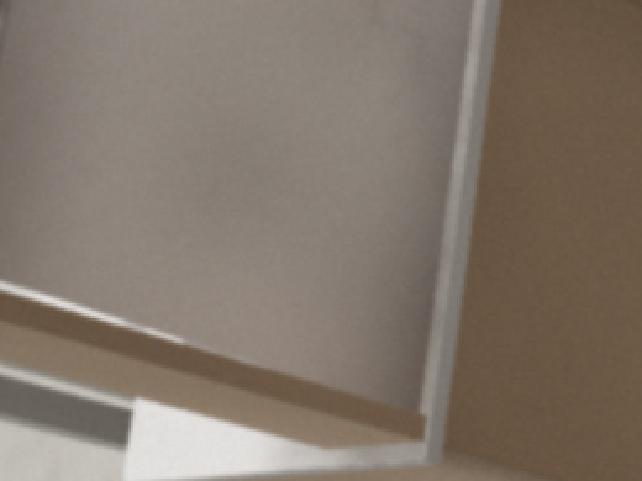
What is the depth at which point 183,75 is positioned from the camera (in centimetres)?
122.4

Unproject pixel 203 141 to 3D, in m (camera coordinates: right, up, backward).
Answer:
(-0.058, 0.049, -1.227)

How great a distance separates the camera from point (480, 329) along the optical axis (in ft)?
4.351

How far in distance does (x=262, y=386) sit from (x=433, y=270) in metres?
0.138

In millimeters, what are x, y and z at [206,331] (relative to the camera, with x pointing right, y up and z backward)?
(-57, -45, -1215)

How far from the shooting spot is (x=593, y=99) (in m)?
1.402

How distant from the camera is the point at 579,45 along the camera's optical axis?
55.09 inches

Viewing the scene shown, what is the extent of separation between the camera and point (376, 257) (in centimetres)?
129.2

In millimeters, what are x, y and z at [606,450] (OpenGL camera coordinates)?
(161, -118, -1374)

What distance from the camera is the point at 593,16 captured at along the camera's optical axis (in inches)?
55.50

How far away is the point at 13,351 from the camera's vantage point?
3.964 ft

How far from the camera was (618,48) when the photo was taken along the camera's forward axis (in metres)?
1.419

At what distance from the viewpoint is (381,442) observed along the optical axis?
1310 mm
